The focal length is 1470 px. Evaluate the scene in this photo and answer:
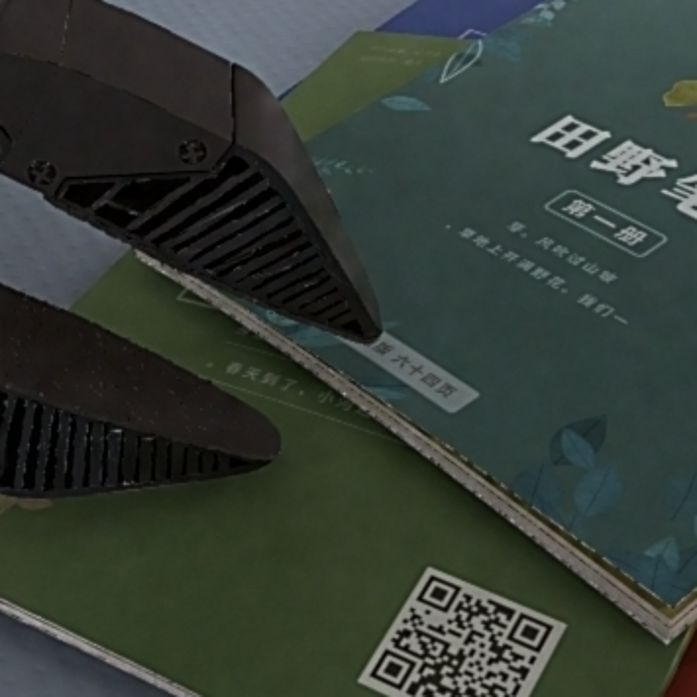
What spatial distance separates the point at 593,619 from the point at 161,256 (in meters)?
0.10

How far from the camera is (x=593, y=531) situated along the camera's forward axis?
0.905ft

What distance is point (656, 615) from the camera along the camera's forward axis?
26.8 centimetres

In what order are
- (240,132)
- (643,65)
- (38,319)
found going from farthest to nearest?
(643,65), (38,319), (240,132)

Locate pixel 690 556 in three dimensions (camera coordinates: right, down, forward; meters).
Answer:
(0.060, 0.037, 0.271)

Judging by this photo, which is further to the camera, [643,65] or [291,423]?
[643,65]

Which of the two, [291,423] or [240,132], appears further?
[291,423]

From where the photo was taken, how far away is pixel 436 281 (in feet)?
1.09

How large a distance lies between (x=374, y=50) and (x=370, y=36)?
0.01 metres

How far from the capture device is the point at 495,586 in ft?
0.92

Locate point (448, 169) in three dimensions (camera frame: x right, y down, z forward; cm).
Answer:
(2.5, -4.5, 36.7)

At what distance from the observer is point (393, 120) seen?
0.39 m

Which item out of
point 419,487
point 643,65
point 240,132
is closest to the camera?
point 240,132

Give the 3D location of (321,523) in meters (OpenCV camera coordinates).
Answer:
(-0.006, 0.035, 0.296)

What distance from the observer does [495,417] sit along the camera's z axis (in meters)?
0.30

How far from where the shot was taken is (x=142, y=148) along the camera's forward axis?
0.23m

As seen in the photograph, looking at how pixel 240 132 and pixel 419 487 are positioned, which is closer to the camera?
pixel 240 132

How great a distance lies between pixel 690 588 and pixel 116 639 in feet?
0.35

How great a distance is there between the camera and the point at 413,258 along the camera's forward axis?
34.0 cm

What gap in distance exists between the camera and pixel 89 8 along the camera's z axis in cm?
23.7

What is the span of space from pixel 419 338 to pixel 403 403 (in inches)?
0.81

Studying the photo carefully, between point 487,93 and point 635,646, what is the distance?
0.567 ft

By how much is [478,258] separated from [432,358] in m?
0.04
